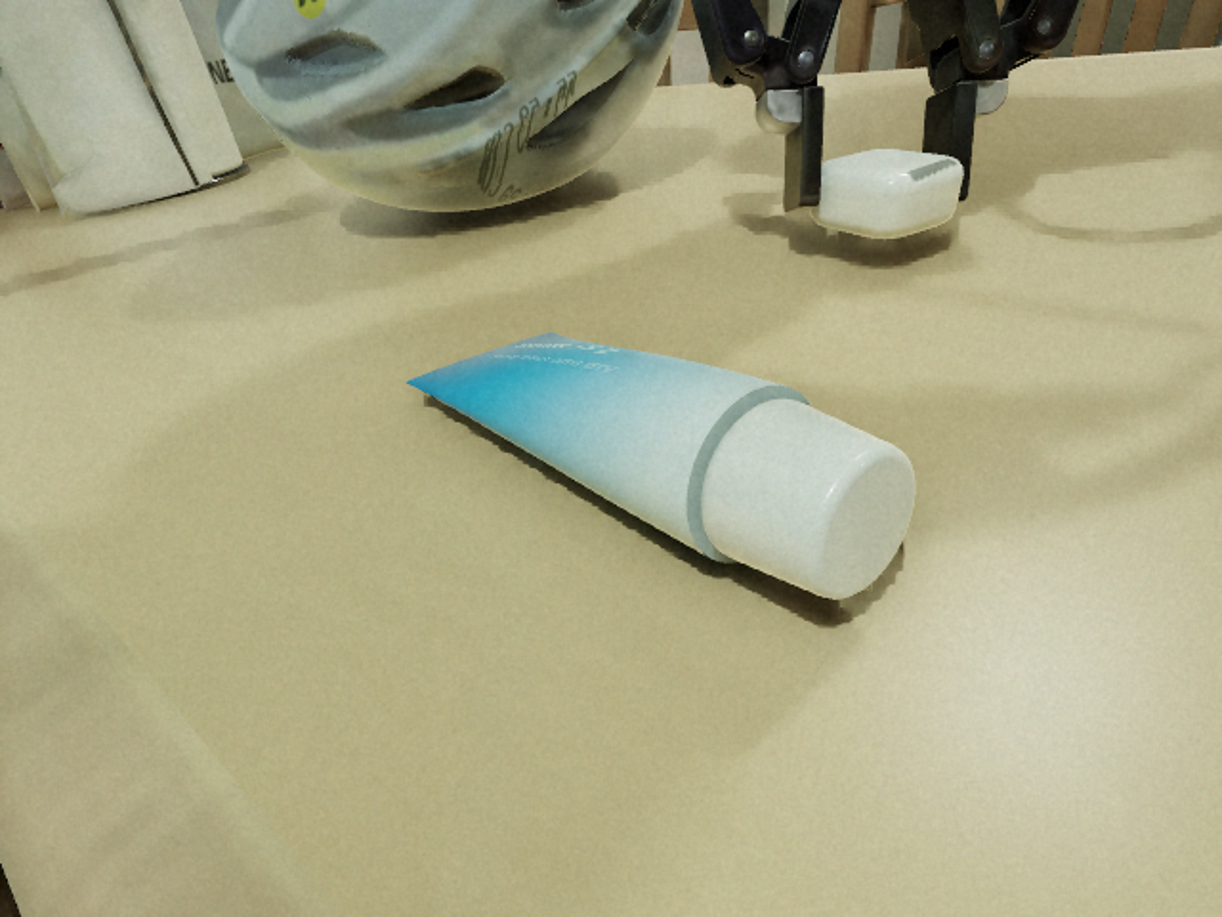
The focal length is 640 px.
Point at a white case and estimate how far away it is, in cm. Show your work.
Position in the image: (881, 211)
Opposite edges: (821, 186), (957, 202)
Size in pixels = sqrt((957 - 821)**2 + (202 - 186)**2) = 137 px
Physical size ~ 4.4 cm
Depth = focal length * physical size / size in pixels = 640 * 4.4 / 137 = 20.6 cm
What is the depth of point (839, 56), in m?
0.776
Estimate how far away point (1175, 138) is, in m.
0.299
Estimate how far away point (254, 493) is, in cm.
15.9
